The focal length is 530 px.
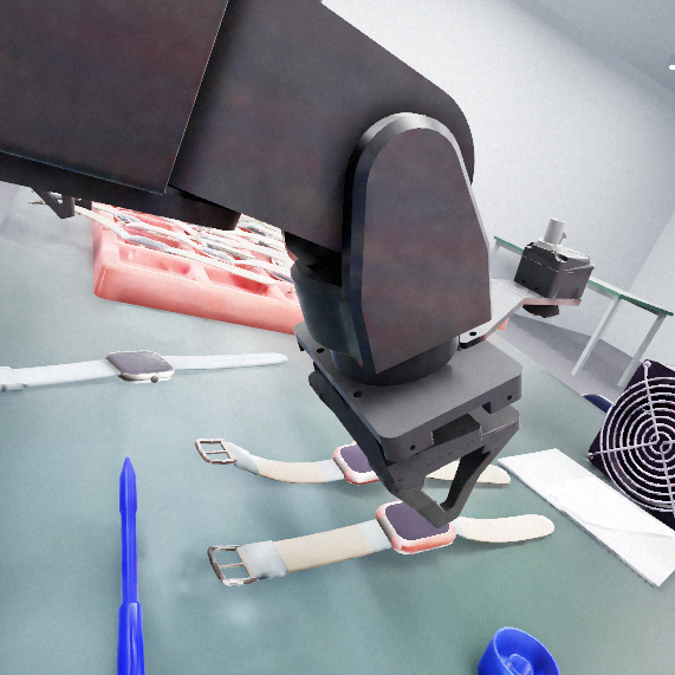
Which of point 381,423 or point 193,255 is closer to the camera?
point 381,423

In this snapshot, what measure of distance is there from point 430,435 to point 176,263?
0.450 meters

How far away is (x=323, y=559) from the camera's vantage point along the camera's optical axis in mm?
269

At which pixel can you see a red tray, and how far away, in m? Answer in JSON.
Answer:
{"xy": [141, 280], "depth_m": 0.502}

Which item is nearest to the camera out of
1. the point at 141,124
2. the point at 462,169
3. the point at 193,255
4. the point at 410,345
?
the point at 141,124

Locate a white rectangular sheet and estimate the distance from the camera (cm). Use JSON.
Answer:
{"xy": [598, 510], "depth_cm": 42.6}

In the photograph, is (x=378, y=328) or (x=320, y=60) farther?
(x=378, y=328)

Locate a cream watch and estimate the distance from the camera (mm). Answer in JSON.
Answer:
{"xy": [255, 557], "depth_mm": 255}

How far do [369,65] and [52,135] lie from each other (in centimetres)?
8.7

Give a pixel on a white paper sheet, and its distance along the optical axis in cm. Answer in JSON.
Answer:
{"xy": [536, 469], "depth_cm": 46.6}

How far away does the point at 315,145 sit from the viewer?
0.158 m

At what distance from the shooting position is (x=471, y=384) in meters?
0.206

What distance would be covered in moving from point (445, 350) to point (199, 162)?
0.119 meters

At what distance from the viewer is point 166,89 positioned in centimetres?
12.2

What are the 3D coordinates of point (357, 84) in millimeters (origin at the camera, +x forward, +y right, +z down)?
(155, 6, -71)

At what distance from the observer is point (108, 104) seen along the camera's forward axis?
4.47 inches

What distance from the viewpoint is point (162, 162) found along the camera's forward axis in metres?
0.131

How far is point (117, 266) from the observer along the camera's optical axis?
495mm

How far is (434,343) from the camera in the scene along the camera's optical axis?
19.7cm

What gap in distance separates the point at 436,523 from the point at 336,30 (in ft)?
0.714

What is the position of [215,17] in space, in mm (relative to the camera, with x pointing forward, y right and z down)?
(123, -26, -70)
